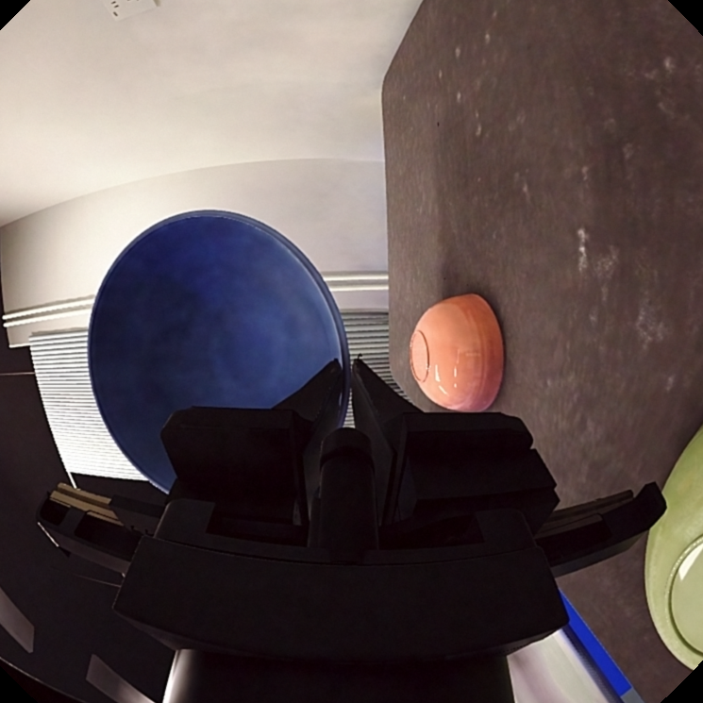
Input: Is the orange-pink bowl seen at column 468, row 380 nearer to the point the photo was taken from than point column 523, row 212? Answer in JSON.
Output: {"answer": false}
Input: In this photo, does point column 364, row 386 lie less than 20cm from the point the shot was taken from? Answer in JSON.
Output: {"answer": true}
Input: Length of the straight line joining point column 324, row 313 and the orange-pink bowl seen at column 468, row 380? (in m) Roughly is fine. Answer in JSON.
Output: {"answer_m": 0.22}
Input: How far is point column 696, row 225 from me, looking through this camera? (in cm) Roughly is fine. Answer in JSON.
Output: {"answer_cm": 9}
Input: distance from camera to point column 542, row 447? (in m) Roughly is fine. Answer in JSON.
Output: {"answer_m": 0.25}
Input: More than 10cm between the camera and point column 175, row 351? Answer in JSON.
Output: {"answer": true}
